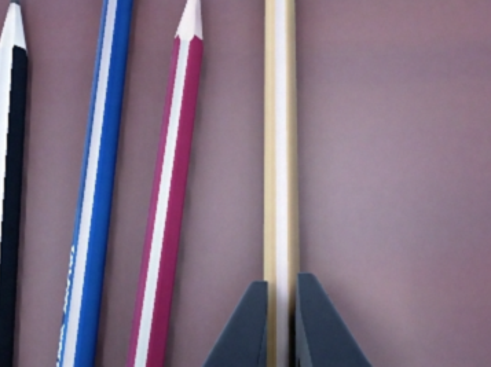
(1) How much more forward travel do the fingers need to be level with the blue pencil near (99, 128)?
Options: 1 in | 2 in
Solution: 1 in
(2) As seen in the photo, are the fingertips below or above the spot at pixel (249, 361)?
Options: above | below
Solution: above
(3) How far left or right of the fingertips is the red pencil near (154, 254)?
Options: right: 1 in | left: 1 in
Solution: left: 1 in
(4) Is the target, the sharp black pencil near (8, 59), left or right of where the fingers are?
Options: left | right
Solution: left
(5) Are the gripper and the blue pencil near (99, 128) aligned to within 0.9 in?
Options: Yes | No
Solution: No
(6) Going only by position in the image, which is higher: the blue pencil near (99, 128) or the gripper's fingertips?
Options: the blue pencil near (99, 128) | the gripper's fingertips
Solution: the blue pencil near (99, 128)
